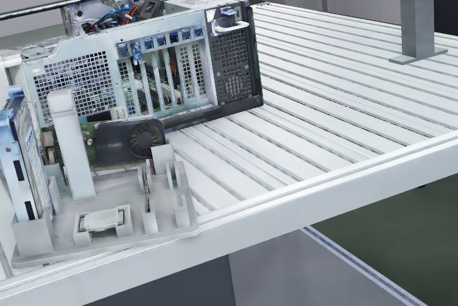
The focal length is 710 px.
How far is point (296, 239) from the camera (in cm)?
214.9
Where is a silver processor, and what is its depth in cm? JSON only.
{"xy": [104, 220], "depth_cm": 79.5}
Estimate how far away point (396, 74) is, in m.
1.205
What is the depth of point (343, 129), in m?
1.005
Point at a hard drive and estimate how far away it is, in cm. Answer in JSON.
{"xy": [17, 158], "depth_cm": 74.3}
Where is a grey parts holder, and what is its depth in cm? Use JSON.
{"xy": [162, 179], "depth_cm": 92.2}
